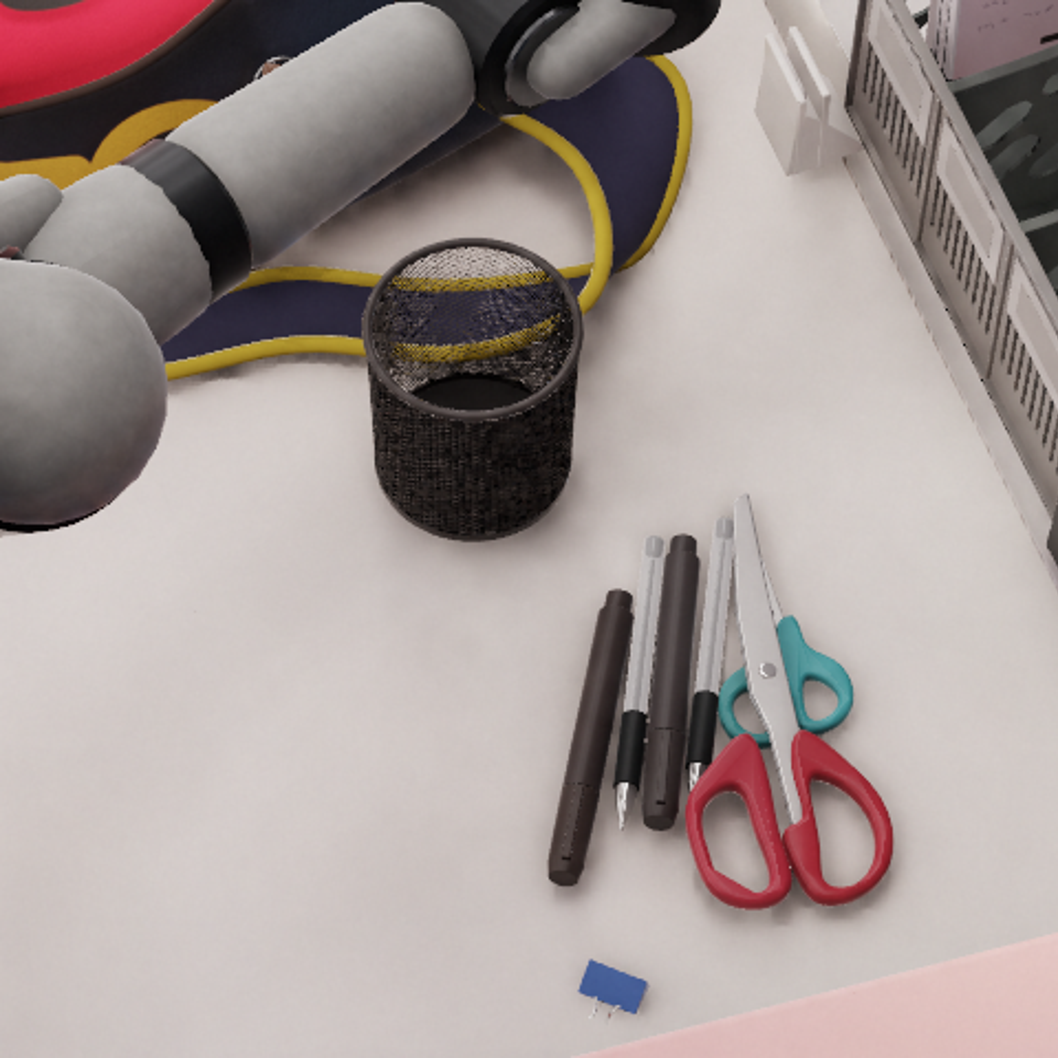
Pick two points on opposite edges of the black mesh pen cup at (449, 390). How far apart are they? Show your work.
Real span: about 8.4 cm
Edges: (370, 390), (576, 390)
Apparent span = 576 - 370 = 206 px
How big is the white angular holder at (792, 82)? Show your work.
Real span: about 6.3 cm
Edges: (765, 42), (826, 165)
Apparent span = sqrt((826 - 765)^2 + (165 - 42)^2) = 137 px
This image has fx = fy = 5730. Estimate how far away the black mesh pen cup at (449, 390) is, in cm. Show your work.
Depth = focal length * real span / apparent span = 5730 * 8.4 / 206 = 233.7 cm
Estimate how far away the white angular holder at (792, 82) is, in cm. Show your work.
Depth = focal length * real span / apparent span = 5730 * 6.3 / 137 = 263.5 cm
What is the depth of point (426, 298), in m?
2.443
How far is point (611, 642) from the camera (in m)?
2.340
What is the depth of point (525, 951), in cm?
227.9
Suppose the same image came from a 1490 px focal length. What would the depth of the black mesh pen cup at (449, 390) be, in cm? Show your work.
Depth = focal length * real span / apparent span = 1490 * 8.4 / 206 = 60.8 cm
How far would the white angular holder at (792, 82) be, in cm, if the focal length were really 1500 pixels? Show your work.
Depth = focal length * real span / apparent span = 1500 * 6.3 / 137 = 69.0 cm
